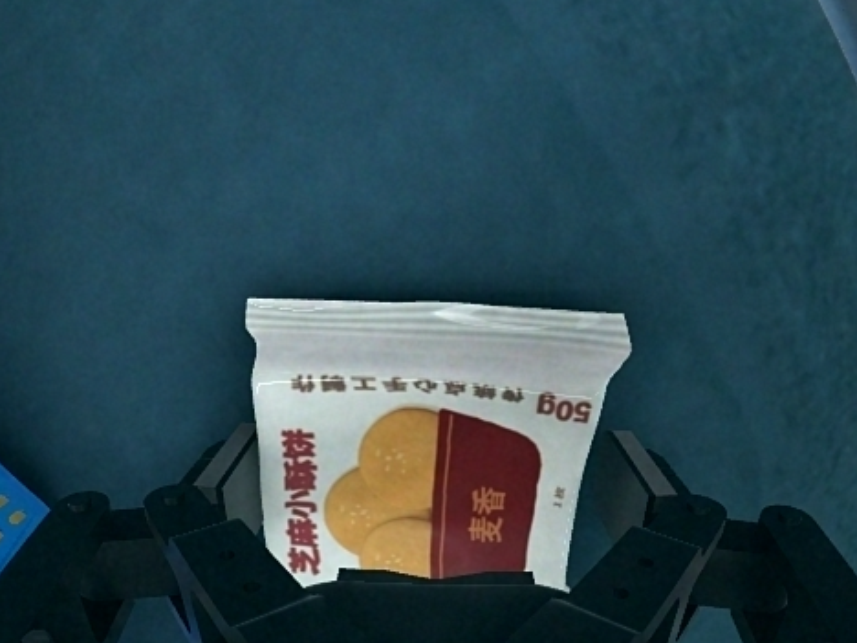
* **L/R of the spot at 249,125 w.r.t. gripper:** Left
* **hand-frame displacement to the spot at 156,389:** Left 0.08 m, then up 0.01 m, then forward 0.01 m
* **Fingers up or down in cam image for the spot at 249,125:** Up
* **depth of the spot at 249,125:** 0.14 m
